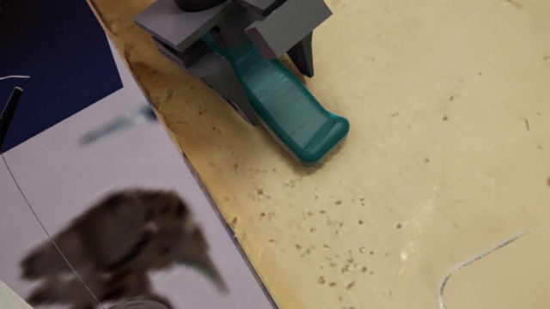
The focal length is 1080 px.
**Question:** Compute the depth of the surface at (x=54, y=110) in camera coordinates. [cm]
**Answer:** 151cm

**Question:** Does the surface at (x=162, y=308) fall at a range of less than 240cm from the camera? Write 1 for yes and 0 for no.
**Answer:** 1

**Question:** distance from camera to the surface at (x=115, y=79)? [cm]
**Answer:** 153cm

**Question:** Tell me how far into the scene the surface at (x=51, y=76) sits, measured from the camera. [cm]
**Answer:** 141cm

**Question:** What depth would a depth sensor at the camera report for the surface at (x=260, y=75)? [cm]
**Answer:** 75cm

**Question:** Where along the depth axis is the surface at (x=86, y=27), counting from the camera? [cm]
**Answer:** 135cm

